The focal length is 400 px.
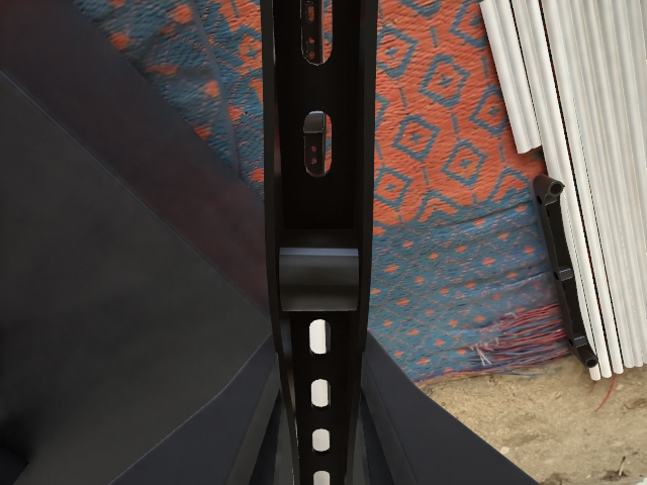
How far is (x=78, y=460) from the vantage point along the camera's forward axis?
1.175 feet

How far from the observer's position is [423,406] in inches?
2.59

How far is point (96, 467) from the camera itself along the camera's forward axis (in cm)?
36.2

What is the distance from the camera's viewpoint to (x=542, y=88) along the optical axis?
0.464 meters

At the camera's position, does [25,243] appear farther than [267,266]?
Yes

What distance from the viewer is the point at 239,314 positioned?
30.5 centimetres

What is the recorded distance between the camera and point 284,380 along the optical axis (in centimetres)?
9.4

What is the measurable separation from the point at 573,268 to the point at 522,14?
1.088 feet

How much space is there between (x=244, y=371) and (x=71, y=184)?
24.7 centimetres

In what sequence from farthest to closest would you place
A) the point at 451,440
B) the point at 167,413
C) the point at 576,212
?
1. the point at 576,212
2. the point at 167,413
3. the point at 451,440

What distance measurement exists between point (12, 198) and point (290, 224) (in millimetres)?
268

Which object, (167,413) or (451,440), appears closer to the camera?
(451,440)

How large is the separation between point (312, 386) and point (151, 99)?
13.12 inches

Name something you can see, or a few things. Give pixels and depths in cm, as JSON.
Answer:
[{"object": "long white rod", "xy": [547, 83], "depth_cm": 46.1}, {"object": "black crossbar", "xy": [320, 223], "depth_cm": 9.2}]

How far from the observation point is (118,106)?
13.25 inches

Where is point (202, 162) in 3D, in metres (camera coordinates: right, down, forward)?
(-0.124, -0.082, 0.411)

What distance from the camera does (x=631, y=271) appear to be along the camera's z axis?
0.557m

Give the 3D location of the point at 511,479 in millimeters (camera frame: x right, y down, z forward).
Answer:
(23, 29, 49)
